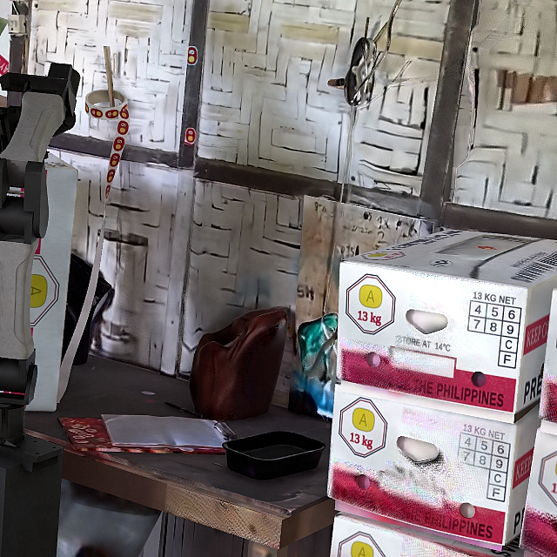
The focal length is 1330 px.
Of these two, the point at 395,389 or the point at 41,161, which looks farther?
the point at 395,389

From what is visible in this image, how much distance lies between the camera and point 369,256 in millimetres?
2361

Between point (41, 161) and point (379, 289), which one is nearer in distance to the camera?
point (41, 161)

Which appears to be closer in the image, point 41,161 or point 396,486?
point 41,161

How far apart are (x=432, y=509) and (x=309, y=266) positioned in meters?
0.805

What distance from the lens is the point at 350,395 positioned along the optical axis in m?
2.380

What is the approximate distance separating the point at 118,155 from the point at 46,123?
1011 millimetres

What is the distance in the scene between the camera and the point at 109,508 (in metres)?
2.727

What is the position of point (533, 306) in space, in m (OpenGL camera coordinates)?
(0.423, -0.047, -2.203)

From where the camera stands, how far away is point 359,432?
2.376 m

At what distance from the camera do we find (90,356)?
334.9 cm

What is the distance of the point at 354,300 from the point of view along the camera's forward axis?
232.2 cm

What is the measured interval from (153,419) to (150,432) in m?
0.092

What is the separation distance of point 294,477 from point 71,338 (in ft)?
2.667

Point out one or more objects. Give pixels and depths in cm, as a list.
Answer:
- sticker roll [110,115]: 313.2 cm
- reddish-brown pouch [245,360]: 289.8 cm
- banana carton [402,485]: 233.9 cm

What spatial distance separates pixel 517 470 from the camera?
7.439 ft

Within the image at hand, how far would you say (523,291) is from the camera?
217.1 centimetres

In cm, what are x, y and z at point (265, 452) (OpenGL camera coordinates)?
(-2.7, -34.5, -263.8)
